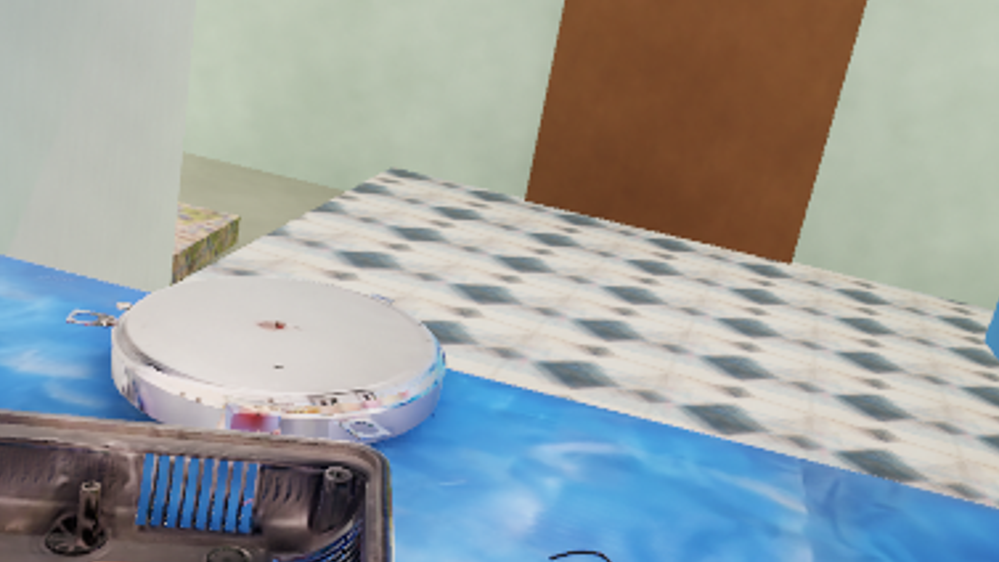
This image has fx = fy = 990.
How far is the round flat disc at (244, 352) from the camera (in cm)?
55.0
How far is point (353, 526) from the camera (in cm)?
42.8
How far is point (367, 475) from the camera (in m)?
0.44
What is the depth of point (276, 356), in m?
0.56
